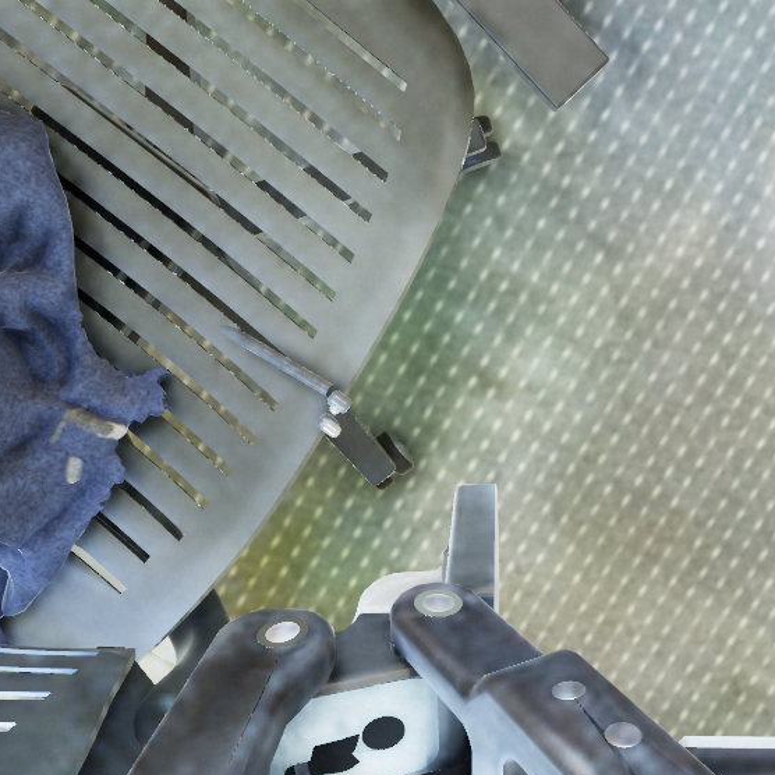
Relative move from jaws to the point at column 17, row 764?
=> 232 millimetres to the left, 188 millimetres down, 157 millimetres forward.
Is the point at column 293, row 446 to the gripper's left or to its right?
=> Left.
How far off is the point at column 375, row 322 from the hand's fingertips?
=> 417 millimetres.
In the direction the gripper is pointing, how far off is the point at column 293, row 446?
=> 382 millimetres.
